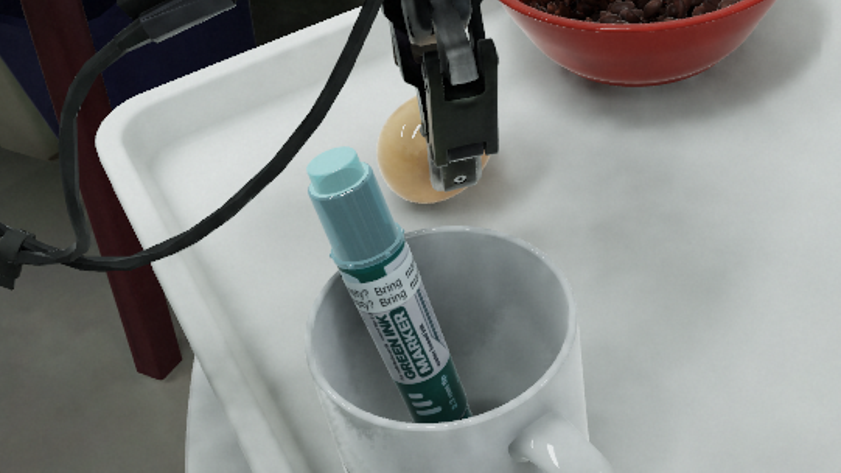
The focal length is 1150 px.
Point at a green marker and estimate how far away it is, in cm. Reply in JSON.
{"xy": [420, 380], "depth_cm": 36.7}
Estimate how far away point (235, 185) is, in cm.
55.9
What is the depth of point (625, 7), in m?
0.573
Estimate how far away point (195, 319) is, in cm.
45.8
